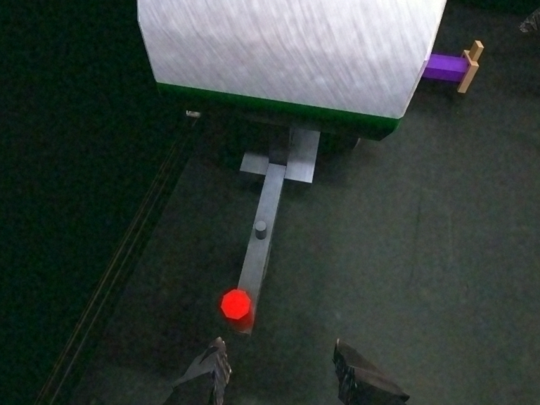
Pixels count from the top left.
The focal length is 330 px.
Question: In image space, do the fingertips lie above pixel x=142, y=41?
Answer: no

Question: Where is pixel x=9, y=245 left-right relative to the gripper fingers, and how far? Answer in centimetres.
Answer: left: 18.6 centimetres

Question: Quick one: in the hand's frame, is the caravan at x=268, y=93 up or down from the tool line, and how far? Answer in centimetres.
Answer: up: 13.2 centimetres

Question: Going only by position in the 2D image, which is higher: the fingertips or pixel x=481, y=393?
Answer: the fingertips

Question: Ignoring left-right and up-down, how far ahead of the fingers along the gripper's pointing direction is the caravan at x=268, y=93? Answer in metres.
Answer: roughly 0.073 metres

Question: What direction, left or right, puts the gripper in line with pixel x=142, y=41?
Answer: left

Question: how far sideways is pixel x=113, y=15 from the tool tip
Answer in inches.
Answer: left: 5.4 inches

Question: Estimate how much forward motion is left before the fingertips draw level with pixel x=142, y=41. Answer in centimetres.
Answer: roughly 19.7 centimetres

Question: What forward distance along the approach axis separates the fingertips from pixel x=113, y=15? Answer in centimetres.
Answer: roughly 15.2 centimetres

